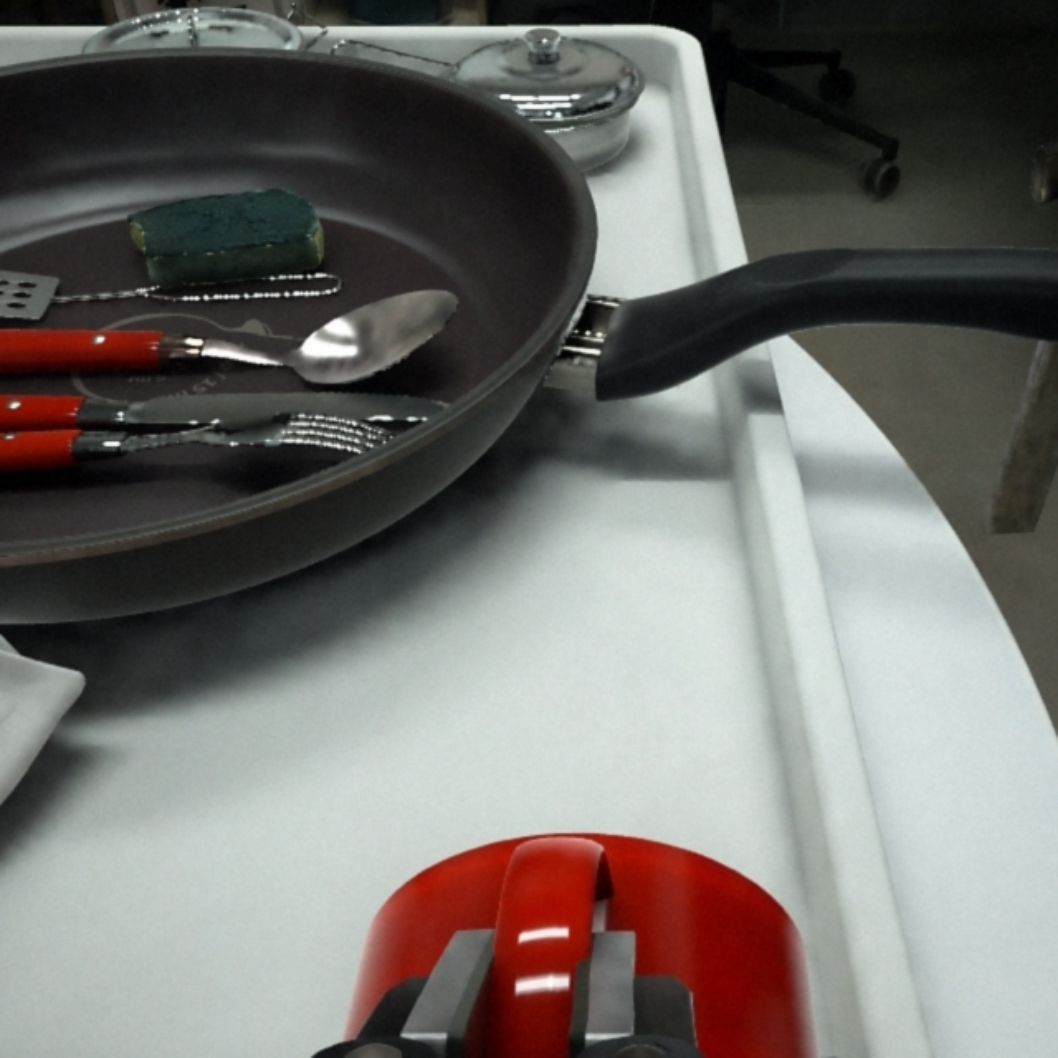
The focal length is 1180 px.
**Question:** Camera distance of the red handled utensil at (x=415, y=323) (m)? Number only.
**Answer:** 0.413

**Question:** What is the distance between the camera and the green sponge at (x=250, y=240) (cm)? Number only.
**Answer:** 45.0

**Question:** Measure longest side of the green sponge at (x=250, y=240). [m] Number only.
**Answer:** 0.067

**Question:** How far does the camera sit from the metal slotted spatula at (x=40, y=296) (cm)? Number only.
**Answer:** 44.3

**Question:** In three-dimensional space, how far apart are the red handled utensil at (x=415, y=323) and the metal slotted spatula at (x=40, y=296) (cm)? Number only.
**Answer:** 15.1

